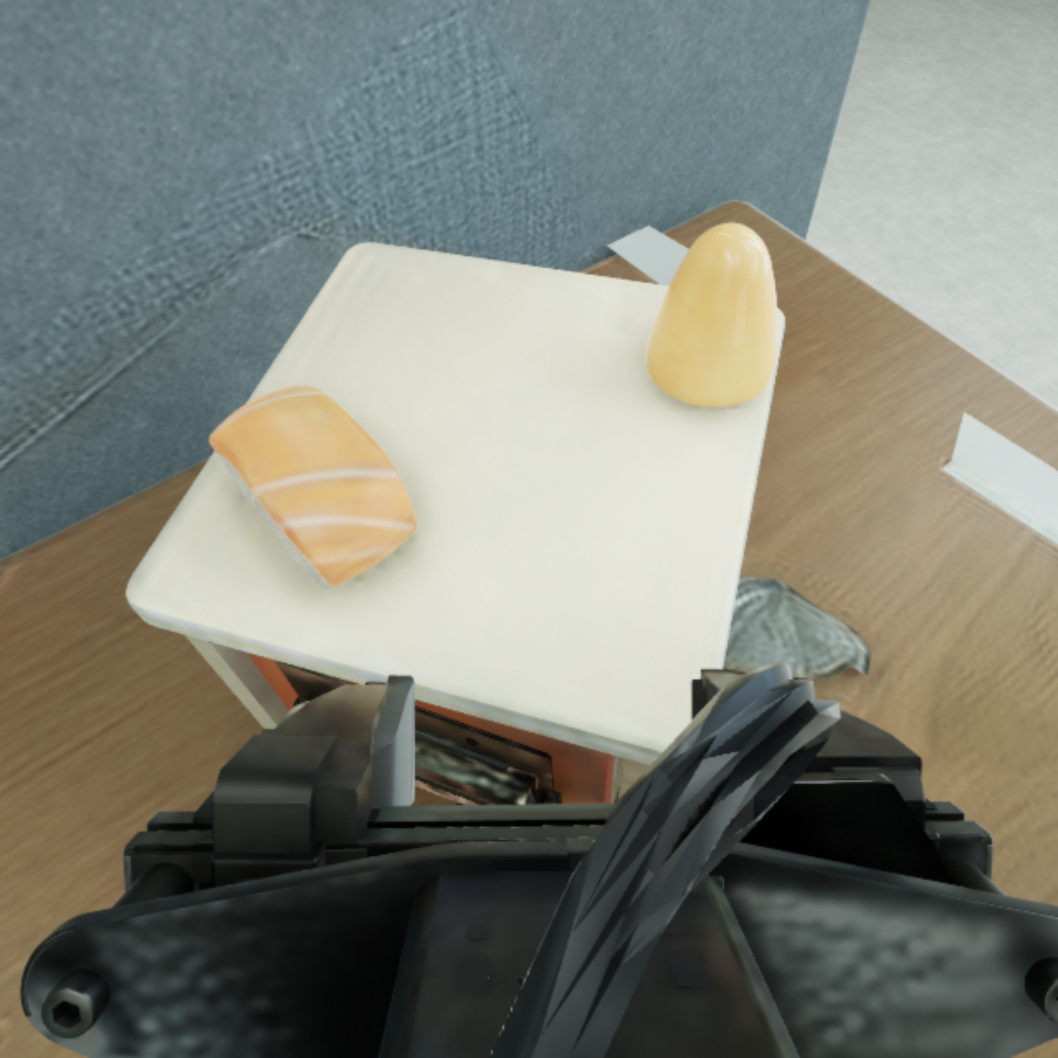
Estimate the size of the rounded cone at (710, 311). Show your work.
Actual size ≈ 4.6 cm
Opposite edges: (710, 228), (710, 406)
Size in pixels = 406 − 228 = 178 px
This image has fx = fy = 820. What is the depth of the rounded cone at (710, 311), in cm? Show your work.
Depth = focal length × actual size / size in pixels = 820 × 4.6 / 178 = 21.2 cm
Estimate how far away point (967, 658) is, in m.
0.290
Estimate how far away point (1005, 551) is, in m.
0.315
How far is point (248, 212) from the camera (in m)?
0.311
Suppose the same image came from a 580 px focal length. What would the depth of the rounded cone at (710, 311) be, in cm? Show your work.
Depth = focal length × actual size / size in pixels = 580 × 4.6 / 178 = 15.0 cm
